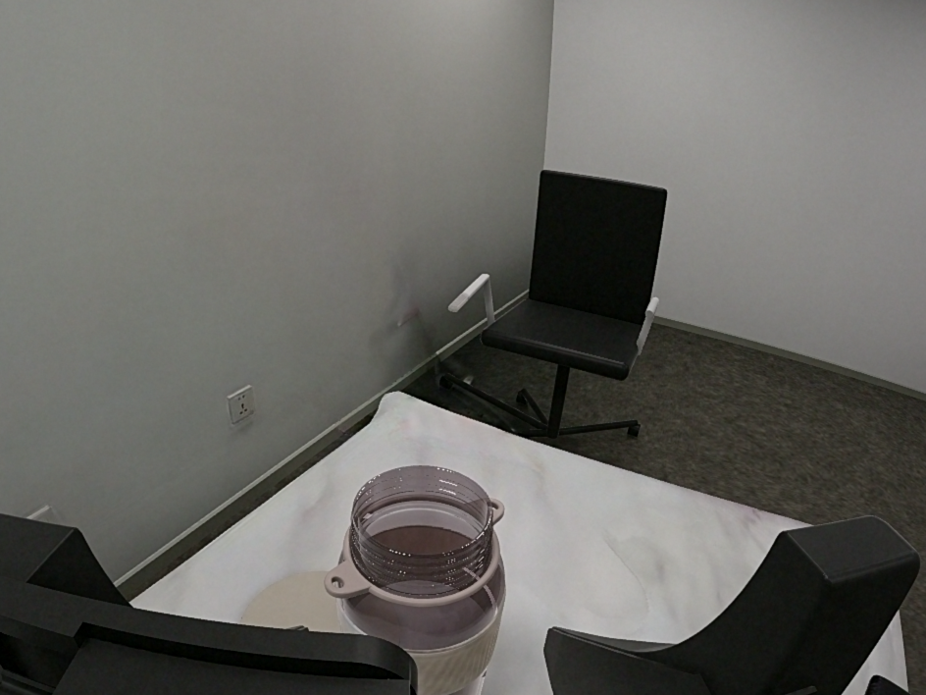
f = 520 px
- Quick check: fingertips to the surface at <356, 579>, along the approach axis, how far?
- Looks like 5.1 centimetres.
- In the direction the gripper is pointing, how far off is the surface at <608, 542>?
- Something like 26.6 centimetres.
- In this wrist-cam shot, is the surface at <356, 579> right of the fingers? Reply YES or NO.
- NO
- What distance along the pointing axis separates the jaws from the surface at <492, 552>?
- It's 7.1 centimetres.
- State the lateral offset of the surface at <608, 542> with respect to the gripper tips.
- Approximately 16.9 centimetres to the right.
- Is the surface at <492, 552> leftward or rightward of the gripper?
- Hmm, right.
